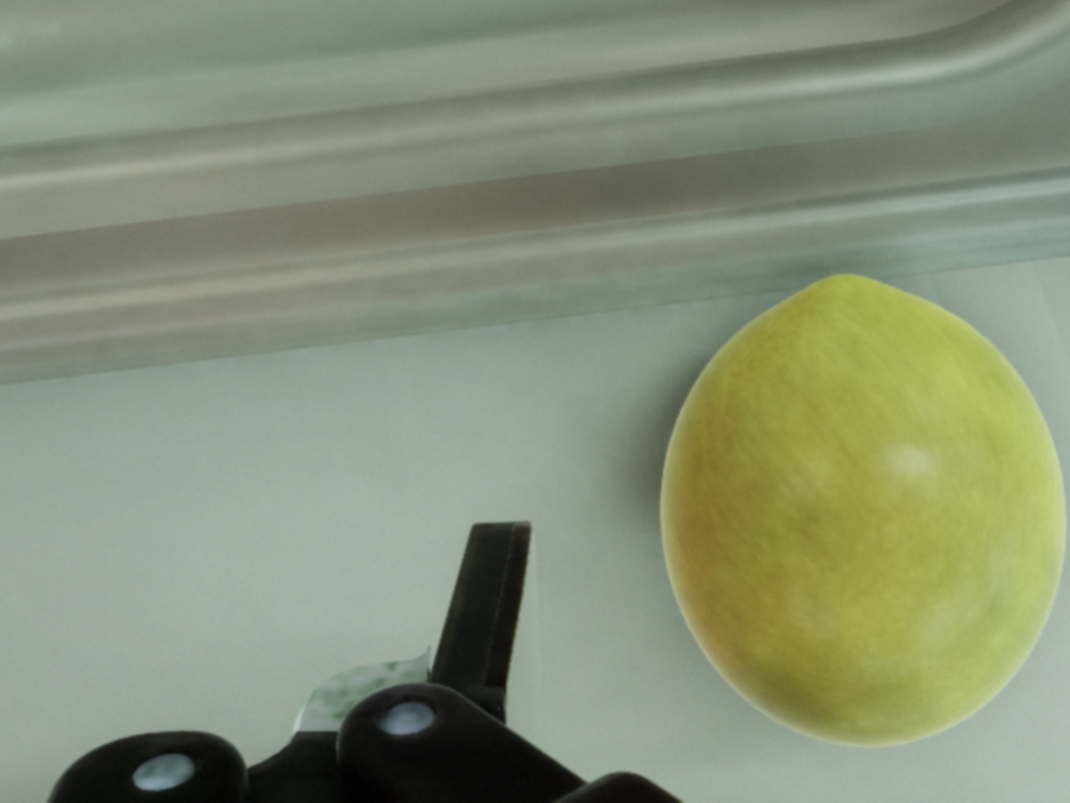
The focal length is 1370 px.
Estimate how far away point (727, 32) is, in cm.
24.2
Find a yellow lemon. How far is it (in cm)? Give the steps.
Position in the image: (857, 489)
Endpoints: (764, 714), (961, 320)
Apparent span = sqrt((961 - 764)^2 + (714 - 320)^2) = 441 px
Physical span ≈ 6.0 cm
Depth = focal length * physical span / apparent span = 1370 * 6.0 / 441 = 18.6 cm
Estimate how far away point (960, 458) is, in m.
0.17
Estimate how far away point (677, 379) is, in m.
0.22
